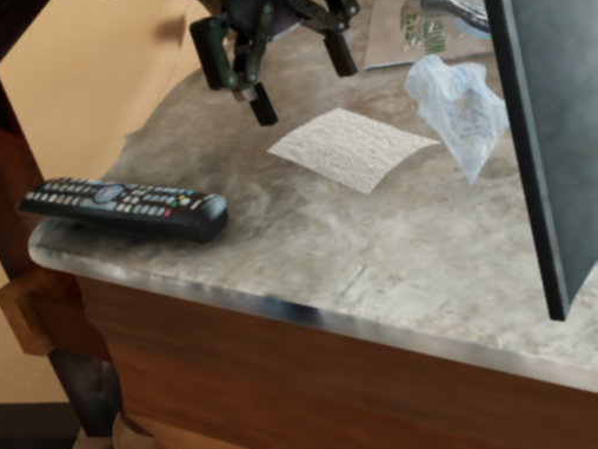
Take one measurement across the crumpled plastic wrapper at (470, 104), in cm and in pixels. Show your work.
True span ≈ 5.1 cm
Edge pixels: (436, 129), (490, 90)
Span in pixels = √((490 - 436)² + (129 - 90)²) = 67 px
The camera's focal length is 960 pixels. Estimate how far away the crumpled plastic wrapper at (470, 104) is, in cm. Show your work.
Depth = focal length · true span / span in pixels = 960 · 5.1 / 67 = 73.1 cm
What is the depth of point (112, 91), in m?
2.36
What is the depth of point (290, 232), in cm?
73.4
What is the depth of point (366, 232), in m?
0.71
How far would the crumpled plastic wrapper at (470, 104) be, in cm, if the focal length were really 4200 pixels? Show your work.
Depth = focal length · true span / span in pixels = 4200 · 5.1 / 67 = 319.7 cm
